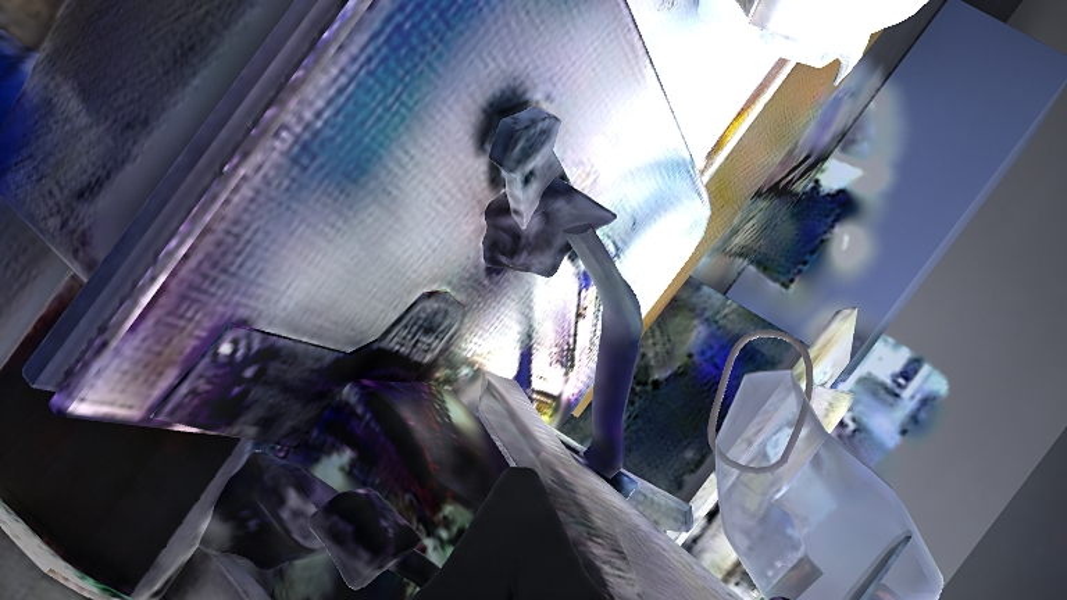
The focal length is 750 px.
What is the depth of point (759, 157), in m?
1.535
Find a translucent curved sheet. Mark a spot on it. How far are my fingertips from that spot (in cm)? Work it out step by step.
Where the fingertips would meet: pixel (520, 499), depth ≈ 11.4 cm
Translucent curved sheet: pixel (830, 514), depth ≈ 43.6 cm
Ahead = object depth - fingertip depth = 43.6 - 11.4 = 32.2 cm
Right of the fingertips ≈ 17.4 cm
Down from the fingertips ≈ 9.4 cm
Total distance = √(ahead² + right² + down²) = √(32.2² + 17.4² + 9.4²) = 37.8 cm
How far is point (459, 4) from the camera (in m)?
0.139
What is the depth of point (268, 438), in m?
0.168
